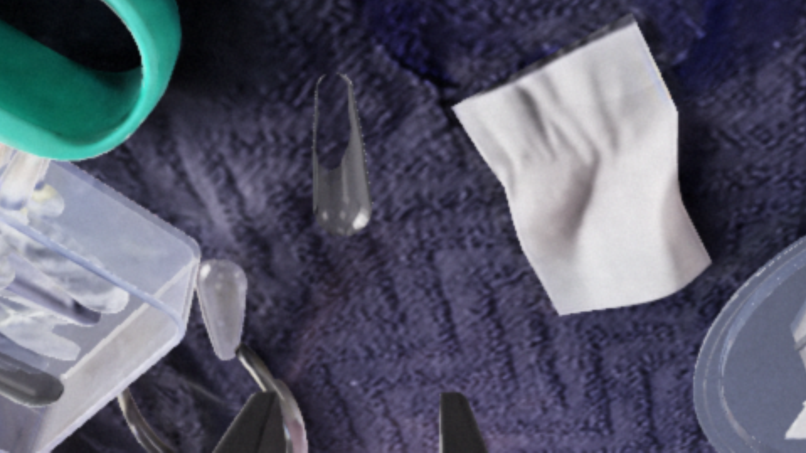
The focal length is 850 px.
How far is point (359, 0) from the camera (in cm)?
13.6
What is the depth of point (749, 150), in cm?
15.7
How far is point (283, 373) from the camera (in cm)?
18.9
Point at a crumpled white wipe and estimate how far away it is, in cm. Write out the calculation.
Location: (588, 149)
Opposite edges: (513, 221), (676, 140)
Size in pixels = sqrt((676 - 513)^2 + (221 - 140)^2) = 182 px
Real size ≈ 3.5 cm
Distance from the camera = focal length * real size / size in pixels = 850 * 3.5 / 182 = 16.3 cm
